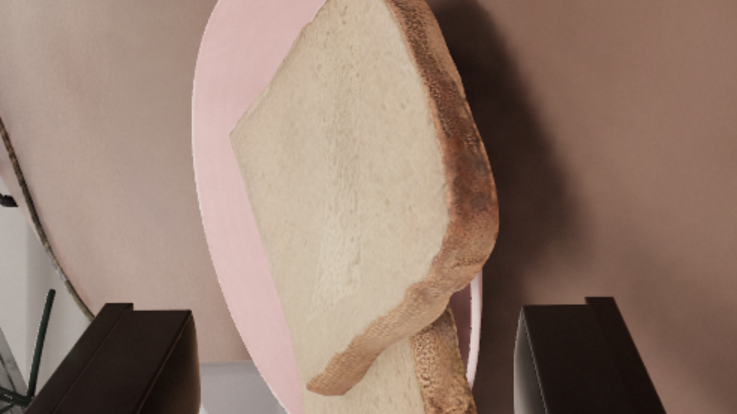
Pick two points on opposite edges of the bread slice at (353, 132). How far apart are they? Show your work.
Actual size ≈ 10.9 cm
Endpoints: (316, 10), (414, 332)
Apparent size = √((414 − 316)² + (332 − 10)²) = 337 px
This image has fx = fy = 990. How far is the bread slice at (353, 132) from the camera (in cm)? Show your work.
Depth = focal length × actual size / apparent size = 990 × 10.9 / 337 = 32.0 cm
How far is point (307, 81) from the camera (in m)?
0.34
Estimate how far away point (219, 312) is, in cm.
54.9
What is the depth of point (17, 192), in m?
0.87
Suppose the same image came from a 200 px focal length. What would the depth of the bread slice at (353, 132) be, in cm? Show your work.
Depth = focal length × actual size / apparent size = 200 × 10.9 / 337 = 6.5 cm
